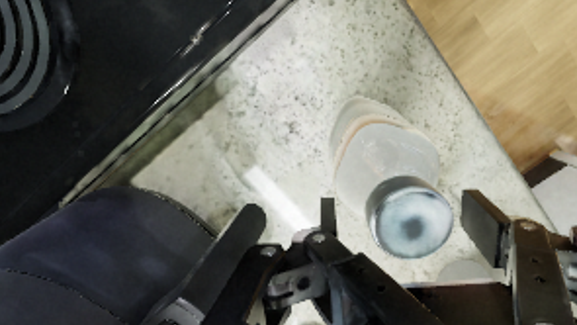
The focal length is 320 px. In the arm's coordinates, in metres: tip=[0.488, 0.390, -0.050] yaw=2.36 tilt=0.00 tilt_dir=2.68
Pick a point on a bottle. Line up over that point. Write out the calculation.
Bottle: pixel (360, 165)
Where the gripper would land: (383, 178)
Error right in the image ≈ -0.017 m
Error up in the image ≈ 0.018 m
Image right, in the arm's axes = (cos(yaw), sin(yaw)) = (cos(2.36), sin(2.36)) = (-0.710, 0.704)
Image up, in the arm's axes = (-sin(yaw), cos(yaw)) = (-0.704, -0.710)
Move = error right × image right + error up × image up = -0.017 × (-0.710, 0.704) + 0.018 × (-0.704, -0.710) = (-0.001, -0.025) m
Target = tip + move = (0.488, 0.390) + (-0.001, -0.025) = (0.487, 0.365) m
Distance to move = √((-0.001)² + (-0.025)²) = 0.025 m
Lined up to begin with (within 0.02 m)? 0.025 ≥ 0.02, so no
